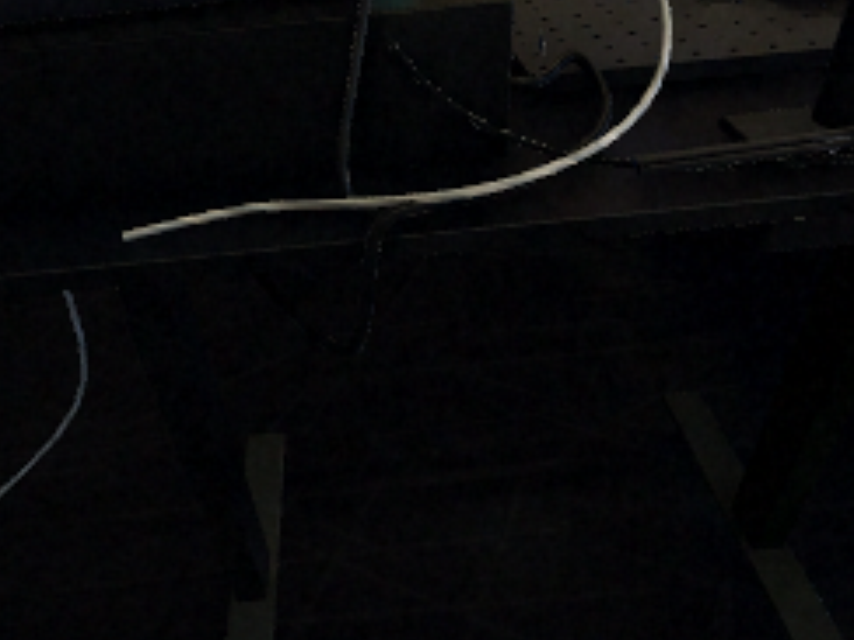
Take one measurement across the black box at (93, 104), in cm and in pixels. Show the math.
True span: about 9.7 cm
Opposite edges: (83, 17), (104, 199)
Span in the image = sqrt((104 - 83)^2 + (199 - 17)^2) = 183 px
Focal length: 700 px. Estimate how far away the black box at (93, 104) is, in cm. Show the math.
Distance = focal length * true span / span in the image = 700 * 9.7 / 183 = 37.1 cm
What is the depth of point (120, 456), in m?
1.44
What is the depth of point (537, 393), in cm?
149.0
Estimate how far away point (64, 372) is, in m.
1.65
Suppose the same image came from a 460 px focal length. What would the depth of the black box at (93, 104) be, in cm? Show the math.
Distance = focal length * true span / span in the image = 460 * 9.7 / 183 = 24.4 cm
